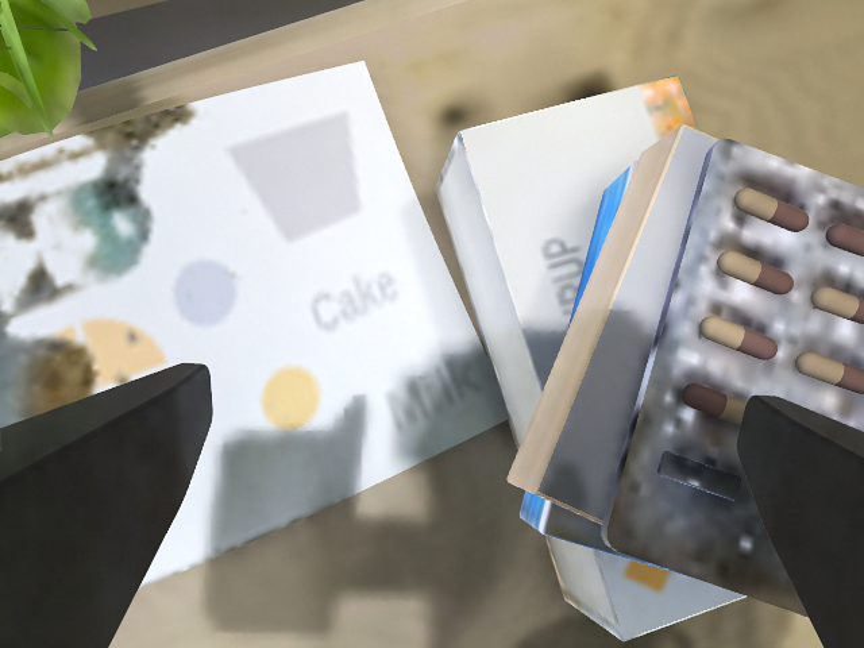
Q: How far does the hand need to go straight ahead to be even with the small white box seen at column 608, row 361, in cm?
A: About 4.7 centimeters
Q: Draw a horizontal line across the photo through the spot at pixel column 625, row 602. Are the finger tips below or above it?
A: Above
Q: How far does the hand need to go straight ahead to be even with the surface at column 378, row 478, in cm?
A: About 11.2 centimeters
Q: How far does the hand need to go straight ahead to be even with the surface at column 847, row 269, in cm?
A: About 6.3 centimeters
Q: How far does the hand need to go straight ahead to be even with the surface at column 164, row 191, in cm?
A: About 15.6 centimeters
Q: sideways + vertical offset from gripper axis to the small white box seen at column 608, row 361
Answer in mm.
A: Right by 33 millimeters, then down by 13 millimeters
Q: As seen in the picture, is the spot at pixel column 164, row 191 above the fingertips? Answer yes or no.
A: Yes
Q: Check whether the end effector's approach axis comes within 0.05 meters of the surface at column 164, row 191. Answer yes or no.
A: No
